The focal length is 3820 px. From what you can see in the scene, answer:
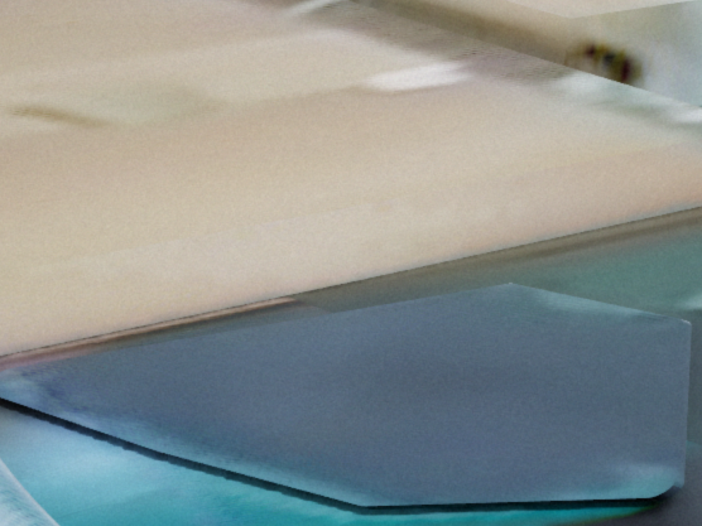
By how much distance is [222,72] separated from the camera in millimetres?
1311

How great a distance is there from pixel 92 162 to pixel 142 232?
77mm

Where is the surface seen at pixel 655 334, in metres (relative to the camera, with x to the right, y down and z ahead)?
(0.091, 0.022, 1.141)

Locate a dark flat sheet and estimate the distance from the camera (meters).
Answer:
(273, 405), 1.038 meters

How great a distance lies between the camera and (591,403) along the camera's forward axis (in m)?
1.070

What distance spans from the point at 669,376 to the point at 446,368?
0.219ft

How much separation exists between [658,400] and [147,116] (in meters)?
0.239

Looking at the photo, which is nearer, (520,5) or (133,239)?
(133,239)

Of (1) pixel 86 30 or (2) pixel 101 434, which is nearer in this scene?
(2) pixel 101 434

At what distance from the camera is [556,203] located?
1237 mm

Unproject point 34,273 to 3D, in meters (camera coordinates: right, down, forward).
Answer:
(-0.088, 0.003, 1.062)

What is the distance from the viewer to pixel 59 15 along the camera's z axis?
4.492 feet

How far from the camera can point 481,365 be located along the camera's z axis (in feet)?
3.586

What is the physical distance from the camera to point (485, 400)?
1062 mm

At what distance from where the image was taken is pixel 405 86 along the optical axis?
1319 millimetres

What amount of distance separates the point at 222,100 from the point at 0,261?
22.3 centimetres

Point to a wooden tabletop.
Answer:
(374,149)

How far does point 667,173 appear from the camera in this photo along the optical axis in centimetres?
128.0
